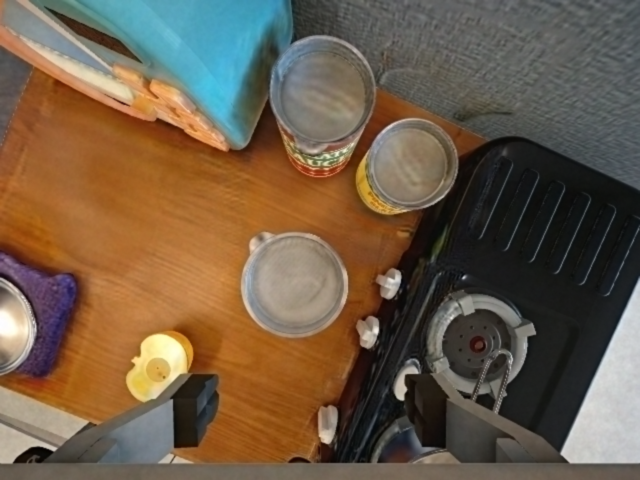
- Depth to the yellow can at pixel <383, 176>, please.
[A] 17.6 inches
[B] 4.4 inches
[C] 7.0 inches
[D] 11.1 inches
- C
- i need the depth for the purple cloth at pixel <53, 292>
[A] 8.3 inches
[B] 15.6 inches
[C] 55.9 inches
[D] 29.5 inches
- A
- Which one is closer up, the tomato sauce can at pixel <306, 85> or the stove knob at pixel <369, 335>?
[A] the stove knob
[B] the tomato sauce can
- B
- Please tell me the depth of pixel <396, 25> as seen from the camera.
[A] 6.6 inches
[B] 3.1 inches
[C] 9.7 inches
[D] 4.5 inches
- A
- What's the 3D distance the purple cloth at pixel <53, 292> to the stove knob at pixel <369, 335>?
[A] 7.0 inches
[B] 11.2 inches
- B
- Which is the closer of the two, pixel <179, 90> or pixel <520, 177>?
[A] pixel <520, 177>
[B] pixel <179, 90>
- B
